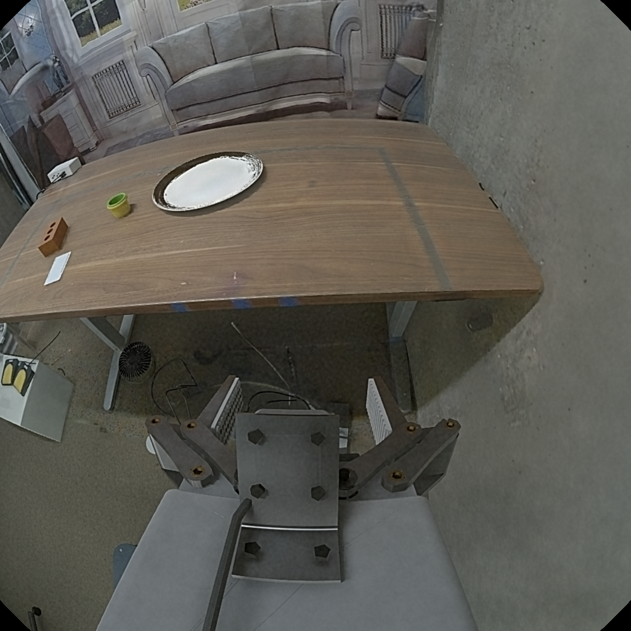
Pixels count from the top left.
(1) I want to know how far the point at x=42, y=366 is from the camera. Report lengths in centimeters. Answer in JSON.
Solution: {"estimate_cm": 97.3}
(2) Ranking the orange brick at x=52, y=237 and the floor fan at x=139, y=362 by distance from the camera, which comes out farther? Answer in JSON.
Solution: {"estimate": "floor fan"}
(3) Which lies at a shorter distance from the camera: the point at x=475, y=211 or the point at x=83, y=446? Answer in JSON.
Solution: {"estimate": "point at x=475, y=211"}
